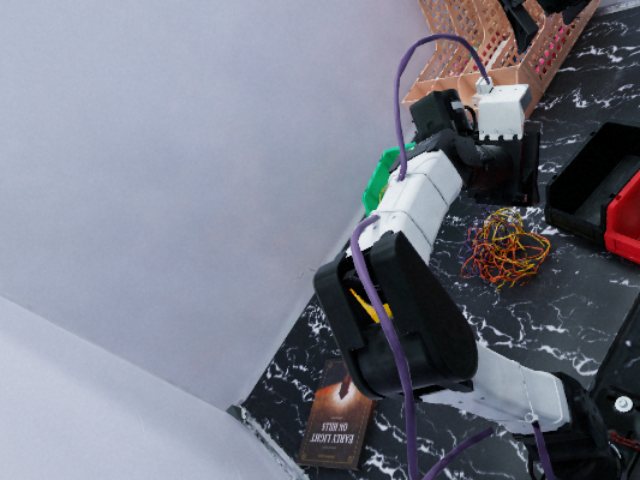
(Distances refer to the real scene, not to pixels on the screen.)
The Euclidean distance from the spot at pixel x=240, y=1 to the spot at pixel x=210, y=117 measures 25.8 cm.
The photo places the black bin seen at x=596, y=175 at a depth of 89.3 cm.
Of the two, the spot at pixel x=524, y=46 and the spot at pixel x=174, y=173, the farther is the spot at pixel x=174, y=173.
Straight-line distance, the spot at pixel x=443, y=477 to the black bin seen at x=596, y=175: 52.8 cm.
